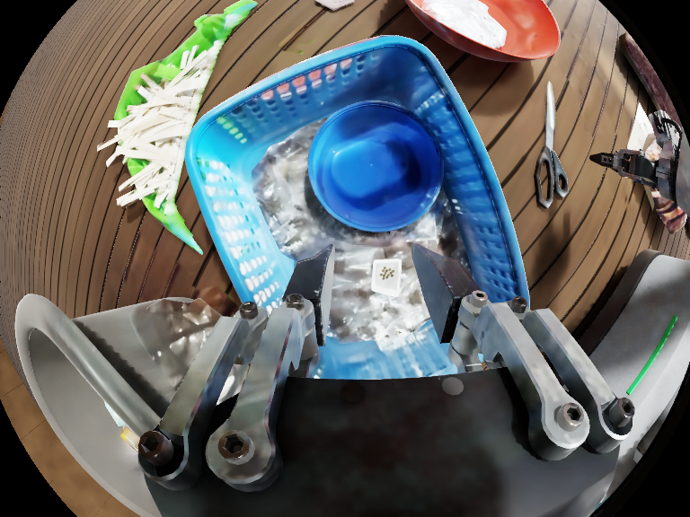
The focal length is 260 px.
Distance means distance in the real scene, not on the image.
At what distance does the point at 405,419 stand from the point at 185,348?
307 millimetres

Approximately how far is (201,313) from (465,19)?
64.8 centimetres

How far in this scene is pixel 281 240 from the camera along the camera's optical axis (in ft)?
1.168

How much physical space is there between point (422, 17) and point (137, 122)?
0.501m

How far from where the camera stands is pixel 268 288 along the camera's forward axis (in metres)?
0.301

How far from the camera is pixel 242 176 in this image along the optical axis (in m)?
0.340

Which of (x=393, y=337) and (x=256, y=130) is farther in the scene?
(x=393, y=337)

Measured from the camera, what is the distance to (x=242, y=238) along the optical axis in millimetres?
286

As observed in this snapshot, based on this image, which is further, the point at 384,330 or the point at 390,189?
the point at 384,330

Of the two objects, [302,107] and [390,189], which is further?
[390,189]

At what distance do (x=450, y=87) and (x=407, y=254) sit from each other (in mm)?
219

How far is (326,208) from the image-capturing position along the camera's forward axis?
0.308 m

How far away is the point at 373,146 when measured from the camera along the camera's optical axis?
13.42 inches

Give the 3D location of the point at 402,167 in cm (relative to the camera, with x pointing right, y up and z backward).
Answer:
(8.1, 13.0, -34.4)

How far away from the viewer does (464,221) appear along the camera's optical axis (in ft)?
1.071

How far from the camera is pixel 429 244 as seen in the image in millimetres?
335

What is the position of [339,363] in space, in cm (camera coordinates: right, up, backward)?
(-0.9, -16.0, -37.1)

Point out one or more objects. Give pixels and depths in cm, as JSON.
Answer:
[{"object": "blue bowl", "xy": [380, 148], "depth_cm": 34.1}]
